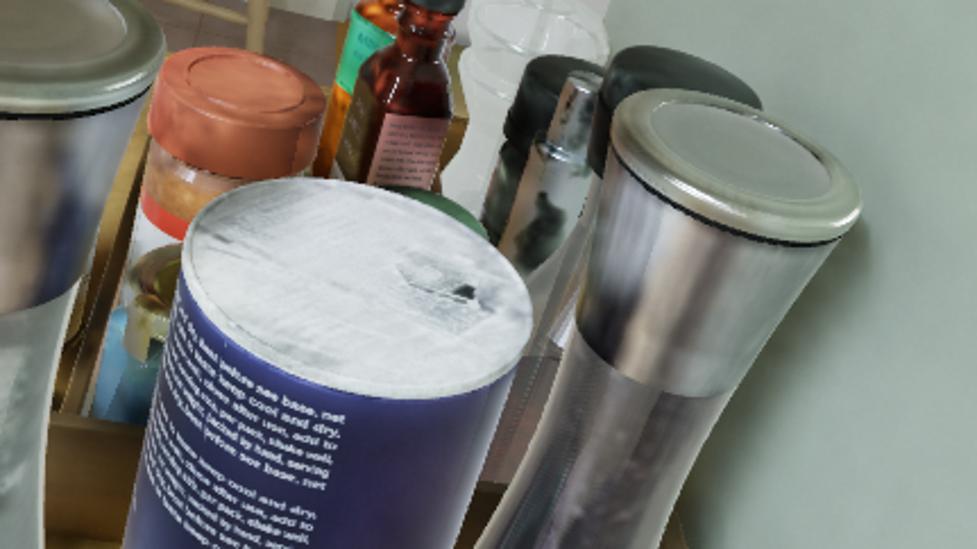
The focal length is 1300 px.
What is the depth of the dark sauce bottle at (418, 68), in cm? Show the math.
Real span ≈ 3.5 cm
Endpoints: (369, 55), (448, 76)
Span in the image = √((448 − 369)² + (76 − 55)²) = 82 px
Distance = focal length × real span ÷ span in the image = 1300 × 3.5 ÷ 82 = 55.5 cm
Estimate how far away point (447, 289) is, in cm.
31.7
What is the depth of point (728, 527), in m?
0.398
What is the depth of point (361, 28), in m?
0.565
